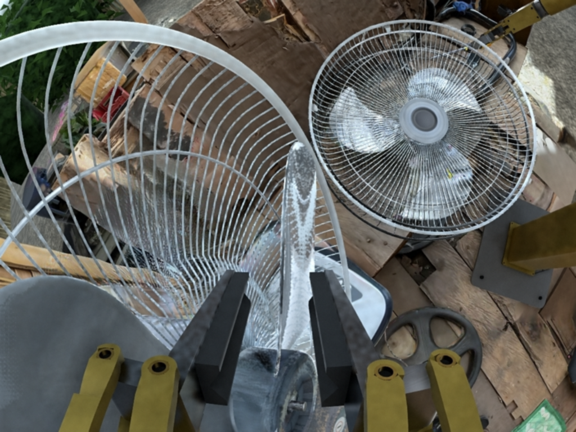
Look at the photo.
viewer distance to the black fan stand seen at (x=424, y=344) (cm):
87.6
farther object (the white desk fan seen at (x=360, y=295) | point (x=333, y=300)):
white desk fan seen at (x=360, y=295)
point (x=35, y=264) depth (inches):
3.0
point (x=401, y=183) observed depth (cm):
56.6
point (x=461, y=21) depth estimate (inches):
24.0
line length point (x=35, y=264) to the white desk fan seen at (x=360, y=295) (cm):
51.2
